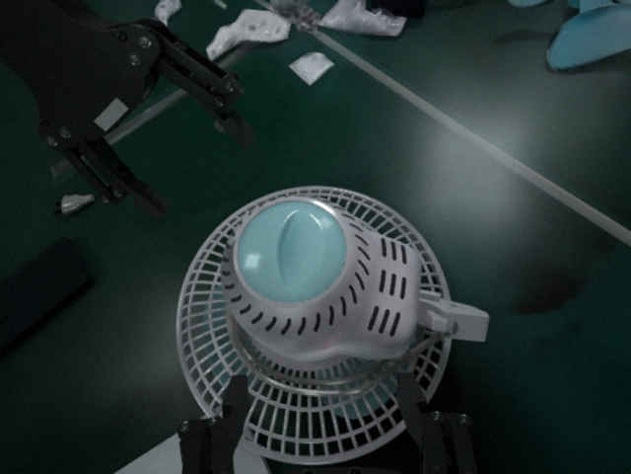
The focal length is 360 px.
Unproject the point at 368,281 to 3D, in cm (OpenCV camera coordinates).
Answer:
(2.6, 2.3, 18.2)

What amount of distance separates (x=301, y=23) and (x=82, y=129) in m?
0.394

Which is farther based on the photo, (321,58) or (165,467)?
(321,58)

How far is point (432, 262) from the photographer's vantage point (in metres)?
0.291

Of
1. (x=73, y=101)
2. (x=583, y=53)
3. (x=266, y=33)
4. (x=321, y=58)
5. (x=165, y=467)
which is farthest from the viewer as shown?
(x=266, y=33)

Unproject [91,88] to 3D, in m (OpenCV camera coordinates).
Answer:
(-0.114, -0.075, 0.184)

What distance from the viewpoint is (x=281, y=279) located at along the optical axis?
16.7 centimetres

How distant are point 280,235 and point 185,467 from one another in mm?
98

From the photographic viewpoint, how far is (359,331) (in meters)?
0.186

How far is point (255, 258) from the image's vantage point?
17.2 centimetres

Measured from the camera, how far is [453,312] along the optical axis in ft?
0.678

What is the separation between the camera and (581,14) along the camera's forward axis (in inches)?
13.98

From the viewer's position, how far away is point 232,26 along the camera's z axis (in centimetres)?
53.6

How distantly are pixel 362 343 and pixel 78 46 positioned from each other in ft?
0.663

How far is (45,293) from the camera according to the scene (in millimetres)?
380

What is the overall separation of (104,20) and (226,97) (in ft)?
0.223

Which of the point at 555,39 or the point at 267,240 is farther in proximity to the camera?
the point at 555,39
